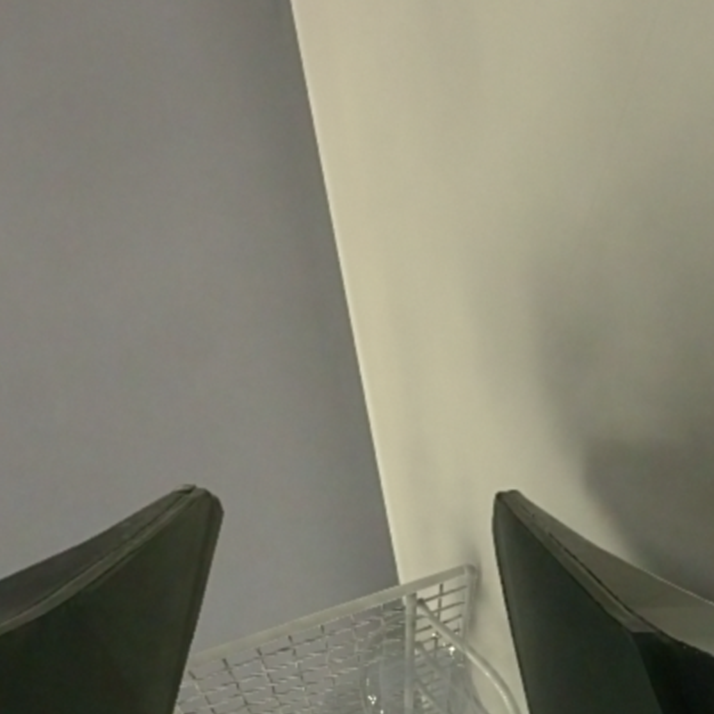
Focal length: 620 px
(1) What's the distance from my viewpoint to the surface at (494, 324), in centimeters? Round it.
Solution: Approximately 17 cm
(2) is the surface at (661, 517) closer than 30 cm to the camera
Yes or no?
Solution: Yes
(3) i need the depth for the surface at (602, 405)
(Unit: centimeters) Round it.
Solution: Approximately 13 cm
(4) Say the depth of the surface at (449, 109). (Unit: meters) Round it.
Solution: Approximately 0.17 m
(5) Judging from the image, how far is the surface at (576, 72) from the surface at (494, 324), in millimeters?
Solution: Approximately 78 mm
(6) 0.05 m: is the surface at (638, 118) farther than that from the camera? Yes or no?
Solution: Yes
